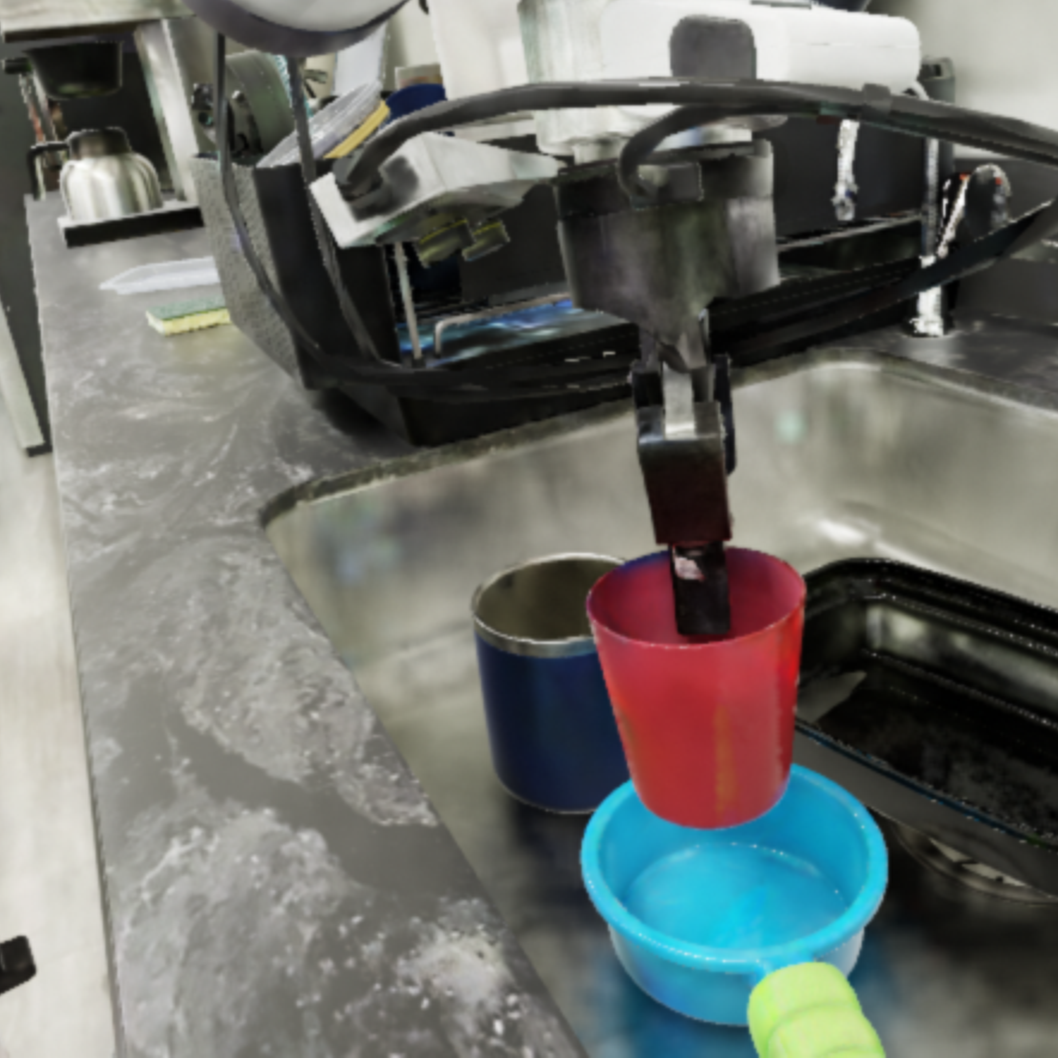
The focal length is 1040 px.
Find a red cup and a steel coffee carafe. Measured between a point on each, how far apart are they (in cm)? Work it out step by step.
Red cup: at (671, 714), depth ≈ 34.5 cm
Steel coffee carafe: at (99, 195), depth ≈ 175.6 cm
Difference across the image ≈ 102.7 cm
Depth difference = 175.6 - 34.5 = 141.1 cm
Total distance = √(difference across the image² + depth difference²) = √(102.7² + 141.1²) = 174.5 cm
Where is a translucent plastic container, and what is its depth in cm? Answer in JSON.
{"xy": [197, 269], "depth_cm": 131.4}
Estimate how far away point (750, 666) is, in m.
0.337
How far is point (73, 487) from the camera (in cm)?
58.0
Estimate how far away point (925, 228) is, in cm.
66.4
